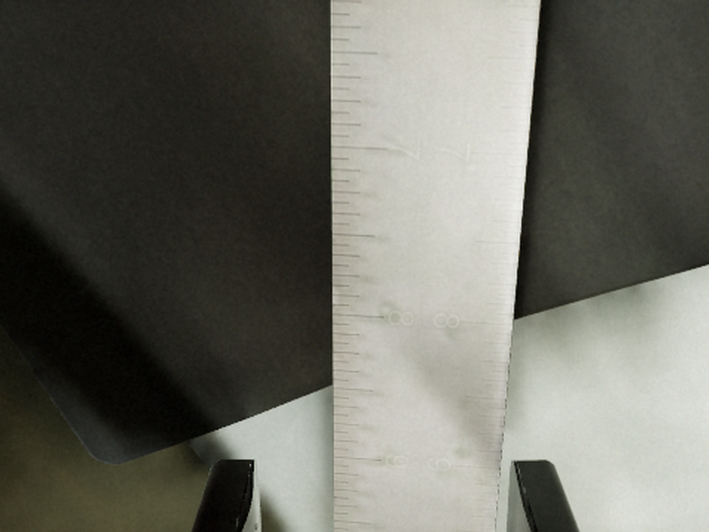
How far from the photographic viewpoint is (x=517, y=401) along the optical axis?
178mm

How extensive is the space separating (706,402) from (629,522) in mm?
30

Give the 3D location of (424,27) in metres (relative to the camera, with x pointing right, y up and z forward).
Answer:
(0.009, 0.030, 0.121)

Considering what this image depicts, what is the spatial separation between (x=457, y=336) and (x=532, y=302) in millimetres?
12

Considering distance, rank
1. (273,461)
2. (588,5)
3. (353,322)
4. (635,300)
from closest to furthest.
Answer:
1. (588,5)
2. (353,322)
3. (635,300)
4. (273,461)

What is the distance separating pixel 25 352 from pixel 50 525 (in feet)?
0.10

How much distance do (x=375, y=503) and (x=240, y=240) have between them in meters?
0.05

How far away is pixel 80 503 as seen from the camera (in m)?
0.17

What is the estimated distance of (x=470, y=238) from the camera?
0.435 ft

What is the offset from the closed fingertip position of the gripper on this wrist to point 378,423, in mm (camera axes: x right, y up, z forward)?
(-1, 16, -13)

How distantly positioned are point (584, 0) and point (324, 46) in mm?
33

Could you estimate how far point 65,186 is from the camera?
13.8 centimetres

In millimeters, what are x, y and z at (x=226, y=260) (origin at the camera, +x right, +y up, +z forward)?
(-18, 1, 141)

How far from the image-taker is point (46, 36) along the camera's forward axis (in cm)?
12.9

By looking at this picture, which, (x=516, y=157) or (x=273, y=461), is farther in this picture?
(x=273, y=461)

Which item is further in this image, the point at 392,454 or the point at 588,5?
the point at 392,454

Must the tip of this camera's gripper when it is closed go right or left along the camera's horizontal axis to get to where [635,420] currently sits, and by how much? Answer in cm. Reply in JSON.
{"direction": "right", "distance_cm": 4.6}

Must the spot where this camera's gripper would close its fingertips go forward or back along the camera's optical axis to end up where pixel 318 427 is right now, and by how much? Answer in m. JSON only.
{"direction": "forward", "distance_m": 0.030}

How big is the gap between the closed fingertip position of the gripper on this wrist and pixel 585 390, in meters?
0.04

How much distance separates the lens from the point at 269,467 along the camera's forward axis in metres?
0.20

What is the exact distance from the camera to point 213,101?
13.0 cm

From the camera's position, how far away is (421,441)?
0.486 ft

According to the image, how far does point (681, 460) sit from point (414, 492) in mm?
55

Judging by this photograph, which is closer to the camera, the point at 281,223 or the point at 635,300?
the point at 281,223

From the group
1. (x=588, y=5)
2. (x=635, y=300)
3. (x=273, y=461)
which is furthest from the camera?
(x=273, y=461)

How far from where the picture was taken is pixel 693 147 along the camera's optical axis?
4.93 inches

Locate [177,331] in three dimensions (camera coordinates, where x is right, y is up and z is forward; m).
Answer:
(-0.027, -0.010, 0.147)
